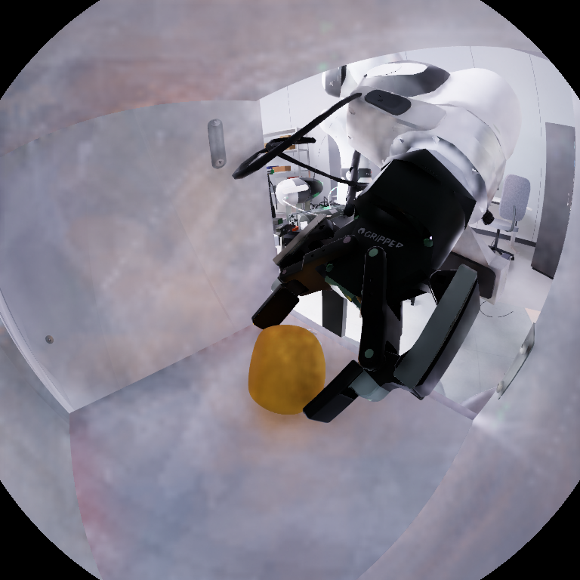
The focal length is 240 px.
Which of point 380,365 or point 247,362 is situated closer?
point 380,365

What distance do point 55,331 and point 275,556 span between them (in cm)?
22.4

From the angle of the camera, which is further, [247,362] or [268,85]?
[247,362]

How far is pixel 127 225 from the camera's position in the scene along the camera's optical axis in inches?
5.92

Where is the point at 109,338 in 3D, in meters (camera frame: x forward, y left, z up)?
(0.164, 0.158, -0.043)

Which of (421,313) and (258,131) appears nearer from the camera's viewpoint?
(258,131)

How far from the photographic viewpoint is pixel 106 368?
16.8 cm

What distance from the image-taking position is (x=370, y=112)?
127 mm

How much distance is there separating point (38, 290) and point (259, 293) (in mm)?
219

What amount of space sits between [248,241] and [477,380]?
1.365m

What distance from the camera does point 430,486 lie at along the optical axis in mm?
95

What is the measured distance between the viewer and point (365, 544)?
72mm

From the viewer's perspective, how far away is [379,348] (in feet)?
0.324

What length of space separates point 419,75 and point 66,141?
283 millimetres

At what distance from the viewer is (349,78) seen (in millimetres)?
380

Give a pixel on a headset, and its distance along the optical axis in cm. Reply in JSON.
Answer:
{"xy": [299, 188], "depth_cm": 76.2}

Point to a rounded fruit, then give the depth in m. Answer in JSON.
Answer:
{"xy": [297, 362], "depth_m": 0.136}

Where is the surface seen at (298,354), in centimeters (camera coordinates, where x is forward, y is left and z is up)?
(13.9, -0.5, -3.8)

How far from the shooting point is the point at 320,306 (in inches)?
67.99
